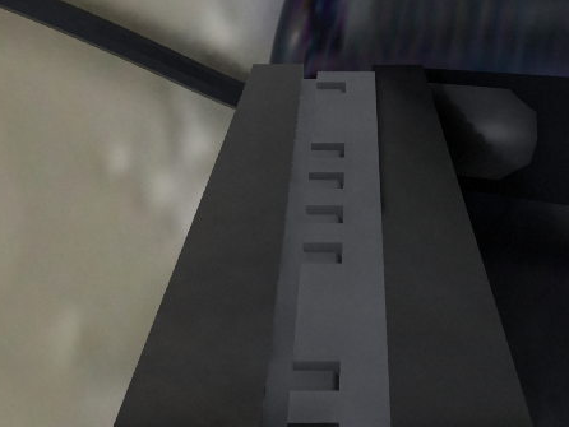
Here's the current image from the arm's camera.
**How far does the camera sit from the spot at pixel (x=288, y=133)?
A. 2 centimetres
B. 7 centimetres
C. 4 centimetres**
B

**Give the 3D distance separating the spot at pixel (x=550, y=289) and the spot at pixel (x=221, y=55).
A. 3 centimetres
B. 5 centimetres
C. 11 centimetres
D. 22 centimetres**
B

**which of the spot at pixel (x=512, y=100) and the spot at pixel (x=221, y=55) does the camera see from farther away
A. the spot at pixel (x=512, y=100)
B. the spot at pixel (x=221, y=55)**
B

**In terms of distance to the camera, which is greater: the spot at pixel (x=470, y=166) or the spot at pixel (x=86, y=408)?
A. the spot at pixel (x=470, y=166)
B. the spot at pixel (x=86, y=408)**
B

**Depth check: which is nearer the camera, the spot at pixel (x=166, y=43) or the spot at pixel (x=550, y=289)?
A. the spot at pixel (x=550, y=289)
B. the spot at pixel (x=166, y=43)**
A

